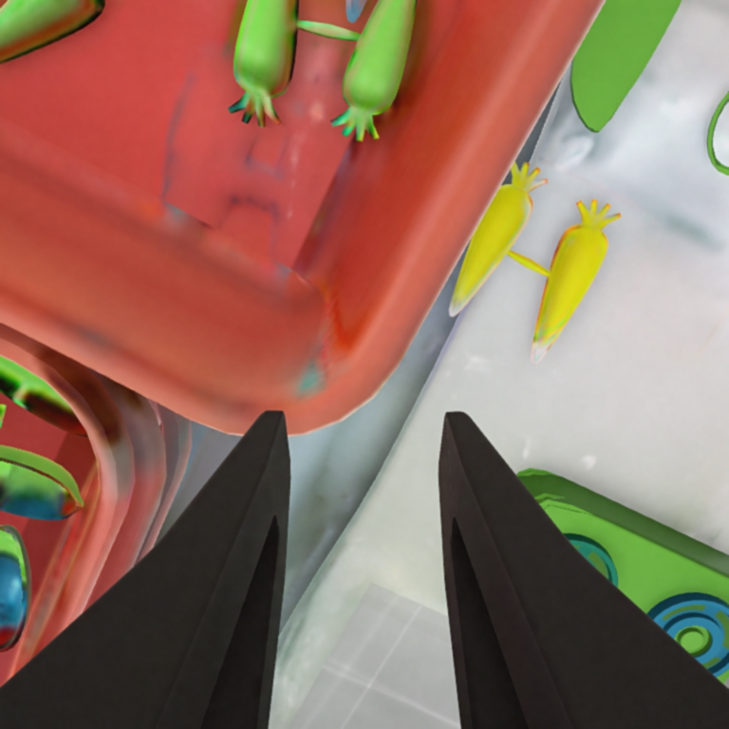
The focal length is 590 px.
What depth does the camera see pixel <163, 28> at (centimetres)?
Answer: Maybe 13.6 centimetres.
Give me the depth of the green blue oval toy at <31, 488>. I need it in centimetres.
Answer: Somewhere near 15.5 centimetres.
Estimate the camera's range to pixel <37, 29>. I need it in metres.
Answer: Approximately 0.133 metres.
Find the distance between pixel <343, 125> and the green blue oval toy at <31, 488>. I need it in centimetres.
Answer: Estimated: 12.1 centimetres.
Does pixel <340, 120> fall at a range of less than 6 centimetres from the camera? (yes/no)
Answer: no
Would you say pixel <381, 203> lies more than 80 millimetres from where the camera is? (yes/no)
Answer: yes
